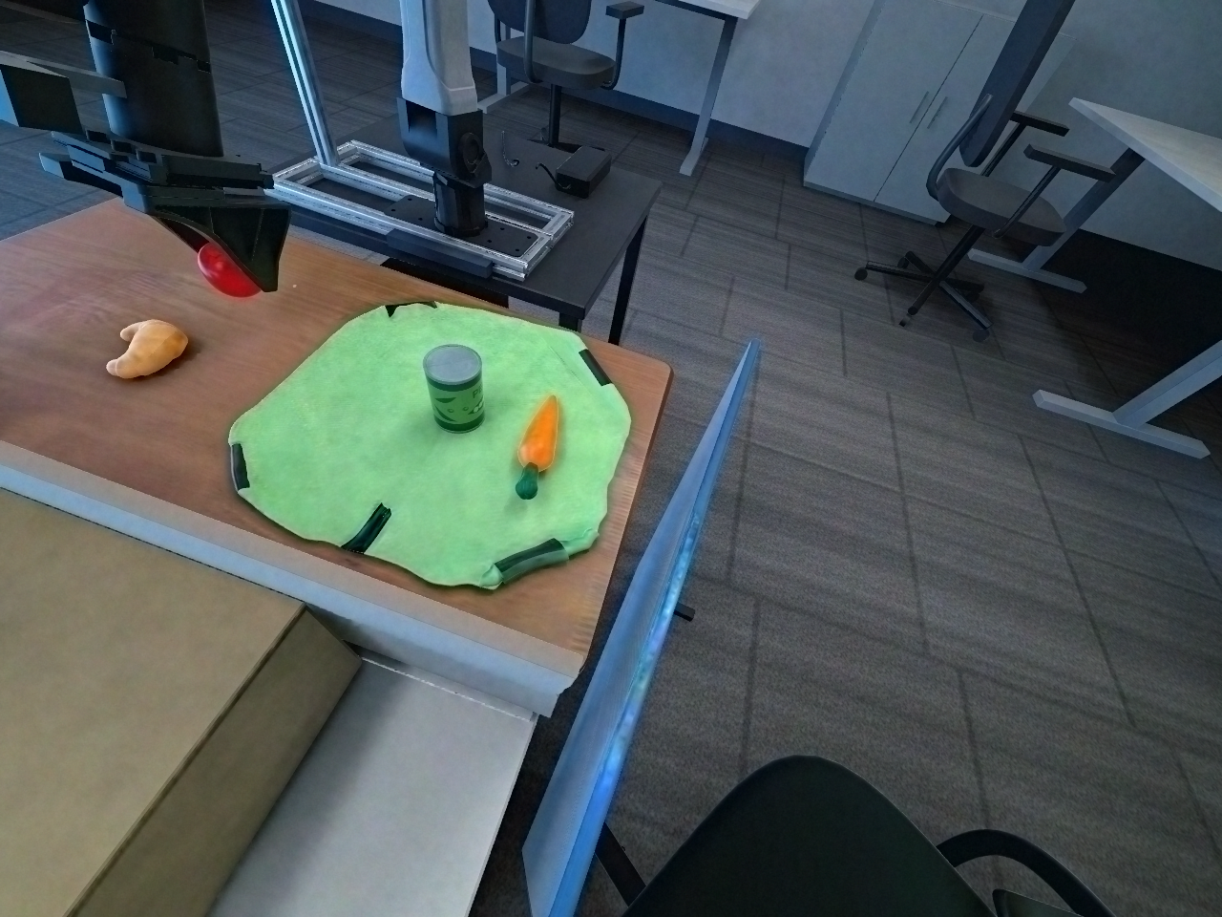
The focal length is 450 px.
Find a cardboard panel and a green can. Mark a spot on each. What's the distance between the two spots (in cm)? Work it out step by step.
Cardboard panel: at (374, 604), depth ≈ 14.5 cm
Green can: at (452, 394), depth ≈ 35.2 cm
Difference across the image ≈ 10.8 cm
Depth difference = 35.2 - 14.5 = 20.7 cm
Distance = sqrt(difference across the image^2 + depth difference^2) = sqrt(10.8^2 + 20.7^2) = 23.3 cm
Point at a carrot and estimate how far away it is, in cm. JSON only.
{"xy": [533, 443], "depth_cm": 35.9}
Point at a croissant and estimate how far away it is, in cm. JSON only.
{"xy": [147, 359], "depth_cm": 36.6}
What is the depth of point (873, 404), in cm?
165.4
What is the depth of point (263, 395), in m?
0.38
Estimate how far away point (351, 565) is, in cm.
30.9
